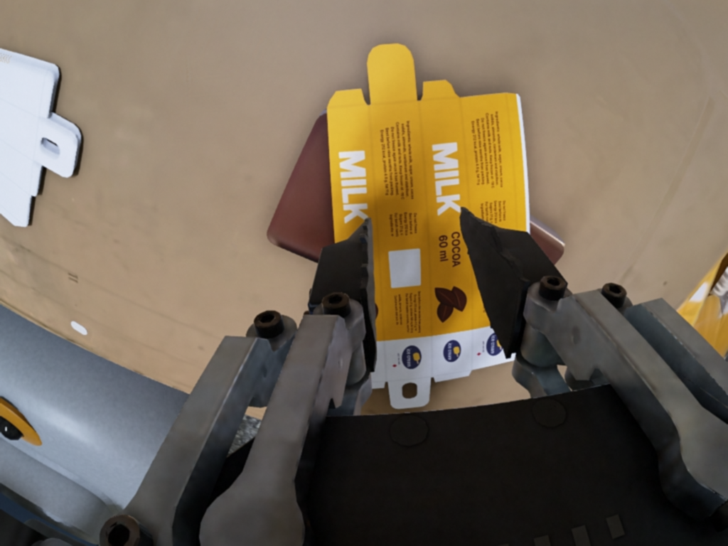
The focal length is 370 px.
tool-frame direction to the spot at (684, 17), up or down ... up
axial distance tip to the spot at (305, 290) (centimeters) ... 8.6
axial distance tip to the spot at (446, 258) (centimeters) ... 6.2
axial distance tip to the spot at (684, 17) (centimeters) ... 6.9
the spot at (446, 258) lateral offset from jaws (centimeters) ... right 2.8
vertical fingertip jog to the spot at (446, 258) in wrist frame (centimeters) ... down 4.9
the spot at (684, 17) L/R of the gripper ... right
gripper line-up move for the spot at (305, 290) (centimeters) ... left 6.0, then down 8.8
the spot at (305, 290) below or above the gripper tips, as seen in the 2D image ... below
